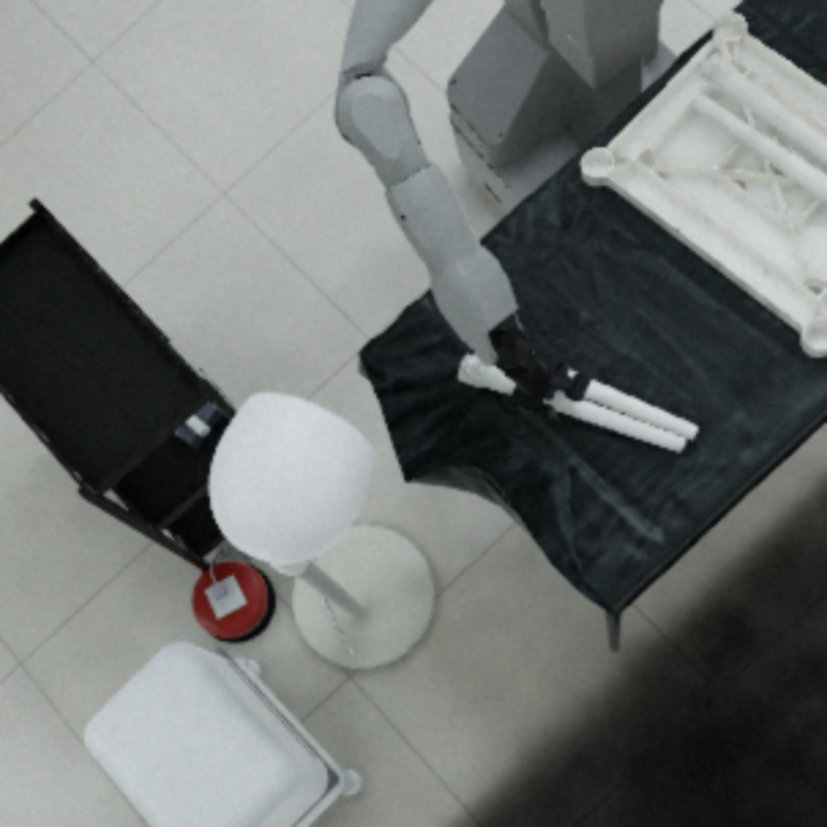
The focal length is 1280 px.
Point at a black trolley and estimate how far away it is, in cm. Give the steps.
Location: (17, 296)
Opposite edges: (48, 449), (167, 338)
Apparent size = √((167 − 48)² + (449 − 338)²) = 163 px
Actual size ≈ 32.5 cm
Depth = focal length × actual size ÷ apparent size = 1280 × 32.5 ÷ 163 = 255.2 cm
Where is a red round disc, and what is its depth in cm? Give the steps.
Location: (238, 615)
Opposite edges: (200, 573), (264, 628)
Apparent size = √((264 − 200)² + (628 − 573)²) = 84 px
Actual size ≈ 20.4 cm
Depth = focal length × actual size ÷ apparent size = 1280 × 20.4 ÷ 84 = 310.9 cm
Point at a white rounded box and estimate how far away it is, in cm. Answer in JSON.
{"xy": [203, 727], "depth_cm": 251.9}
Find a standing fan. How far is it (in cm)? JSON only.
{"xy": [287, 517], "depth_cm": 216.4}
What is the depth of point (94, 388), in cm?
255.8
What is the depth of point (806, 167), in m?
2.26
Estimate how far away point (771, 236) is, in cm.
232.4
